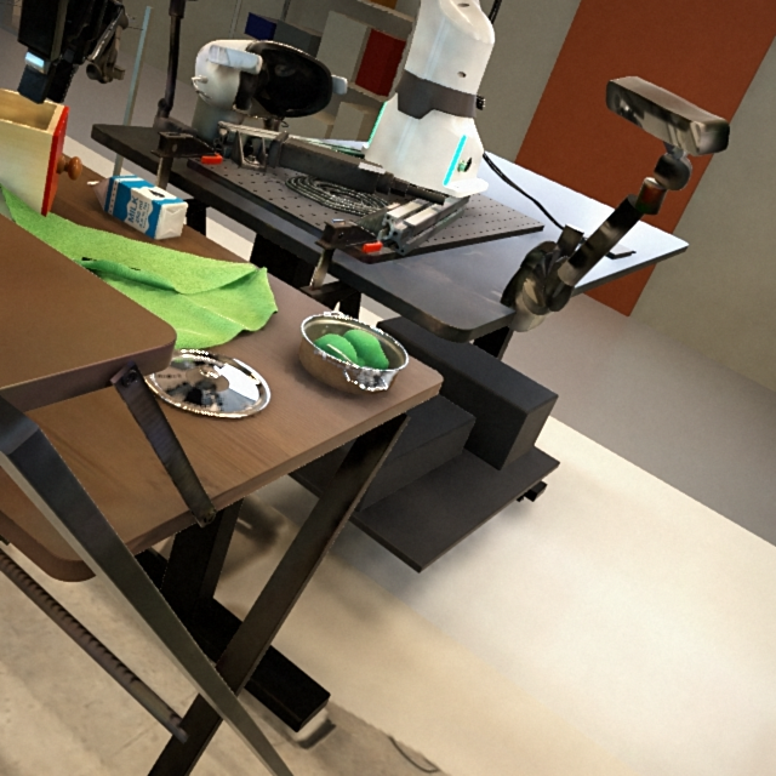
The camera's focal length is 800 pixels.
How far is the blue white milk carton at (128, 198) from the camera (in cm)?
83.3
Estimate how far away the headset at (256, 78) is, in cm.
116.8
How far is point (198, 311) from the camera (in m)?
0.715
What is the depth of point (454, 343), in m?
1.942
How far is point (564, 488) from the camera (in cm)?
226.3
